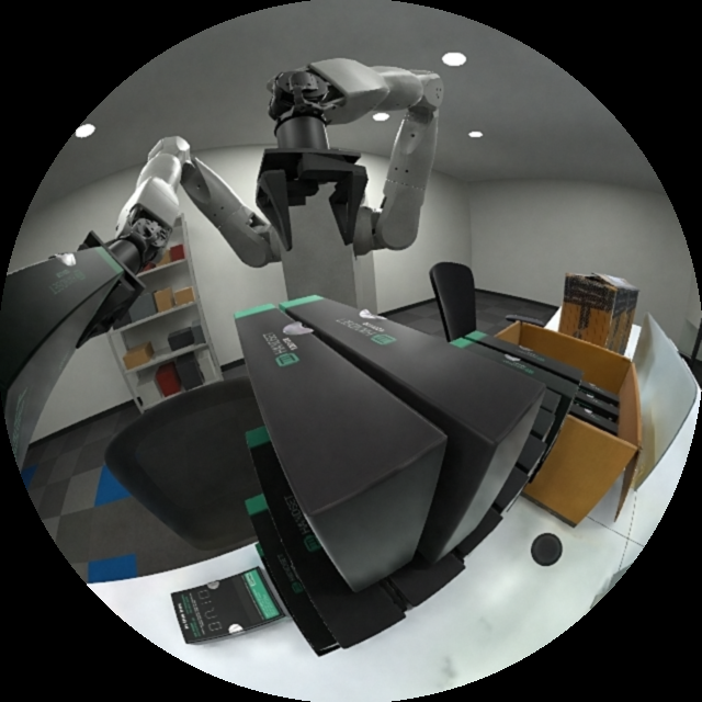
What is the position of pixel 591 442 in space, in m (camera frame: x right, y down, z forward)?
(0.415, 0.158, 0.249)

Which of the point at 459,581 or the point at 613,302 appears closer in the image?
the point at 459,581

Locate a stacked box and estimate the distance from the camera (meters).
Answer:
(341, 486), 0.044 meters

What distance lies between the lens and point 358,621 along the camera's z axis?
6.7cm

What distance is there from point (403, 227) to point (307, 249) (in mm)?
264

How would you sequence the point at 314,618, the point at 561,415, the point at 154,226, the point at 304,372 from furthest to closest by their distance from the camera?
the point at 154,226, the point at 561,415, the point at 314,618, the point at 304,372

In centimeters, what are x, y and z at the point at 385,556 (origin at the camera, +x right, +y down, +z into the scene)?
(1.3, 8.0, 7.0)

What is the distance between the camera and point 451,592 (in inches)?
9.13

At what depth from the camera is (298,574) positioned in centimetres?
9.4

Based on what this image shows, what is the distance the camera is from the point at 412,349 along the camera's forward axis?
0.097 metres

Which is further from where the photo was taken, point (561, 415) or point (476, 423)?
point (561, 415)

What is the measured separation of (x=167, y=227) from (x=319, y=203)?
355 millimetres

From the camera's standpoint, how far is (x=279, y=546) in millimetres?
189

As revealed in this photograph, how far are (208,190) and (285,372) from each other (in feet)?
2.327

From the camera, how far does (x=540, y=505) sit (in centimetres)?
32.0

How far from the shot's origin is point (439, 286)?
111.1cm

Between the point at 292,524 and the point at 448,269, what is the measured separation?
1.353 meters

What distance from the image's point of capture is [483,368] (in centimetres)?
7.8
